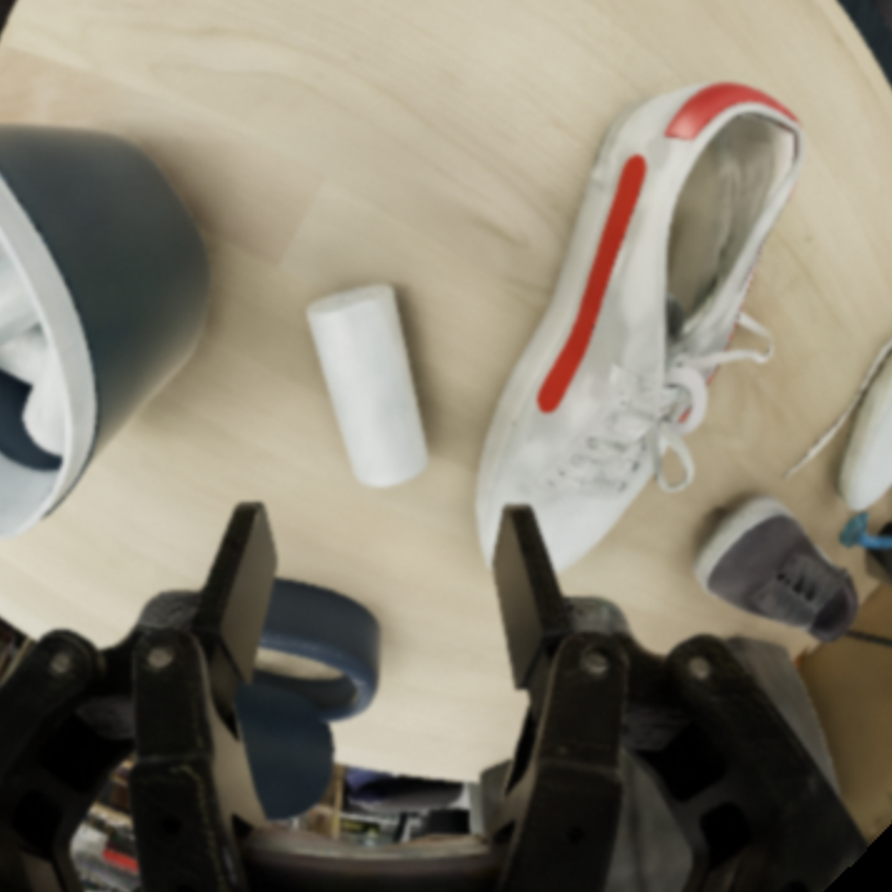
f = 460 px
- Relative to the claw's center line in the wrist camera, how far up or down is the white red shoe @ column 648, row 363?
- 3.0cm up
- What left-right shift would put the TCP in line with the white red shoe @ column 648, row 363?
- 7.9cm right
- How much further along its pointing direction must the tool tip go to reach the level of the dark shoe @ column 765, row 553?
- 5.9cm
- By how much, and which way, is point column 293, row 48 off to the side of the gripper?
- 3.5cm left
